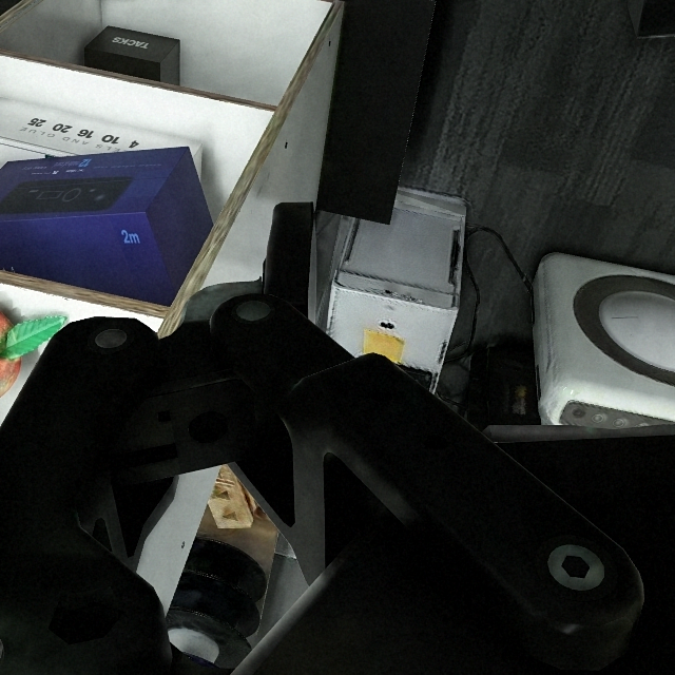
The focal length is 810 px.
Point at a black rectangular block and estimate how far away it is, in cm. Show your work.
Location: (396, 39)
Endpoints: (331, 96), (413, 112)
Size in pixels = √((413 - 331)² + (112 - 96)²) = 84 px
Actual size ≈ 10.8 cm
Distance = focal length · actual size / size in pixels = 810 · 10.8 / 84 = 104.1 cm
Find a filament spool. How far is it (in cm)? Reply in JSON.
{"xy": [225, 596], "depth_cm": 129.6}
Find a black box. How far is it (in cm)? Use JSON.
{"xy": [167, 45], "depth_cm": 99.5}
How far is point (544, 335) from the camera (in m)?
1.471
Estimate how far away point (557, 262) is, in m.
1.625
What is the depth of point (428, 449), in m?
0.079
